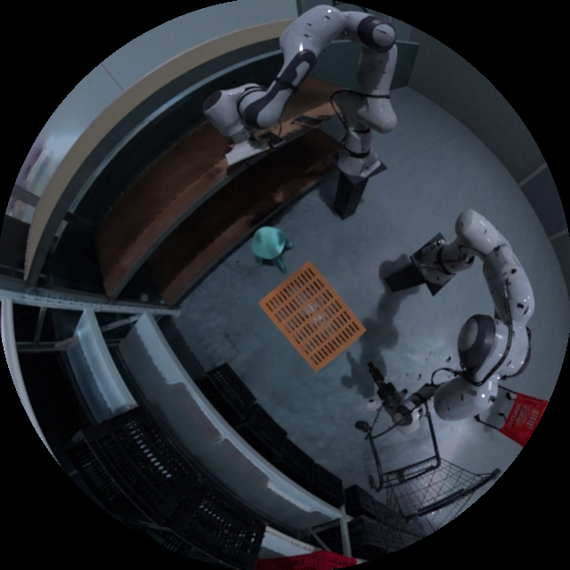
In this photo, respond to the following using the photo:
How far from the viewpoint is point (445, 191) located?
1.232 meters

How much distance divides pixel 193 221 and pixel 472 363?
1.608m

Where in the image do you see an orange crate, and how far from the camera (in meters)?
[264,305], 1.000 meters

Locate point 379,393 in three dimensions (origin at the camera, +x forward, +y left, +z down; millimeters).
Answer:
(633, -368, 420)

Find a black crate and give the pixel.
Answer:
(206,489)

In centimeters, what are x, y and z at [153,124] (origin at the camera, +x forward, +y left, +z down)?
(68.2, 74.0, -90.6)

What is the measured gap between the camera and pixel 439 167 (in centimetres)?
126.7

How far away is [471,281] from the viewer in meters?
1.107

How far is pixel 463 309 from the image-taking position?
43.00 inches

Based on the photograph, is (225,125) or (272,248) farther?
(272,248)

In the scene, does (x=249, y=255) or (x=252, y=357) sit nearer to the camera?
(x=252, y=357)

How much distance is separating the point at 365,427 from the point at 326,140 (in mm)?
2120

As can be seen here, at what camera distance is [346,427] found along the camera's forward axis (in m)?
1.091

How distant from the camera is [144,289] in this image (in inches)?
55.96

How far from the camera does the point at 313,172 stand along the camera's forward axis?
1.253 m

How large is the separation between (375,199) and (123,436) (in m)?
2.049

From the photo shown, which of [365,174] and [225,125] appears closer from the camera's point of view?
[225,125]

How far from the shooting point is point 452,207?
1.206m

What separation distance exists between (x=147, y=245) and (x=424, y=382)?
187.9cm
